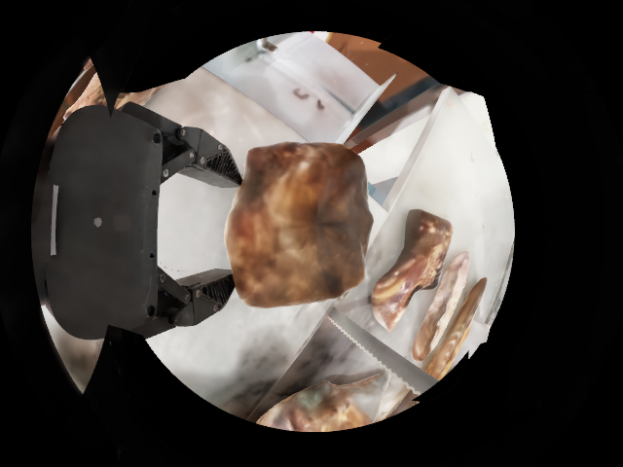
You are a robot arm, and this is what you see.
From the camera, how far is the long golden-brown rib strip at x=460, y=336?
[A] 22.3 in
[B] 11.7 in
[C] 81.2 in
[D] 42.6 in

B

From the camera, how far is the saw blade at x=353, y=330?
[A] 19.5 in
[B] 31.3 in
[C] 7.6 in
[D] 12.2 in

C

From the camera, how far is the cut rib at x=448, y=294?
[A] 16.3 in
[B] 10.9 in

B

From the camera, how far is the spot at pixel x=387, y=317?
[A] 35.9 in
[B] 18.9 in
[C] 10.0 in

C

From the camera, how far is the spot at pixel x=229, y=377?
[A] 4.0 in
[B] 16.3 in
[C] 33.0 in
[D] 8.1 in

D

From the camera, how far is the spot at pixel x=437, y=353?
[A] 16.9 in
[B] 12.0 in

B

